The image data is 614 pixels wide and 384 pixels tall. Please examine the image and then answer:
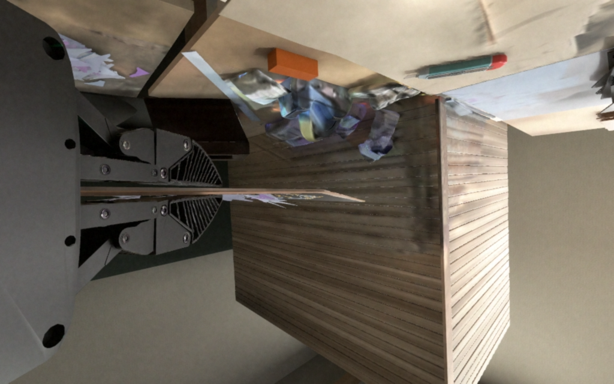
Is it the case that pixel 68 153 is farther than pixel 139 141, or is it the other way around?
pixel 139 141

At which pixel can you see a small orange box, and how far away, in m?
[296,67], 0.470 m

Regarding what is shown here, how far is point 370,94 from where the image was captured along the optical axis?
62.7 centimetres

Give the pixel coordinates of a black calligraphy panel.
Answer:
(338, 197)

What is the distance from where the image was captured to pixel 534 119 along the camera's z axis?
101.6cm

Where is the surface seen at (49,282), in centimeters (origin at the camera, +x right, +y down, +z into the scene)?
(-6.1, 2.1, 6.2)

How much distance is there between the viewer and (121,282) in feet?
5.507

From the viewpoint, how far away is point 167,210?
0.127 m

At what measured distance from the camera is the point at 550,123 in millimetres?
1138

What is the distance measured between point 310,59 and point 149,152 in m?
0.444

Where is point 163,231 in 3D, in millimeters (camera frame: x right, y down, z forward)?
(-68, 19, 125)

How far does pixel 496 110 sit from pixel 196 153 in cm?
98.2

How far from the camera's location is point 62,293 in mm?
65

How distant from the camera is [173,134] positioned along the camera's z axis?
0.431ft

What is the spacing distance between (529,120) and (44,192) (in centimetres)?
139.9

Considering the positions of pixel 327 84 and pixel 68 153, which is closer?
pixel 68 153

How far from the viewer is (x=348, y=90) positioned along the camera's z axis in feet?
2.176

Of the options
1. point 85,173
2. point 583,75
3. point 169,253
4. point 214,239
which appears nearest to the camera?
point 85,173

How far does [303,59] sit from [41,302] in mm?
499
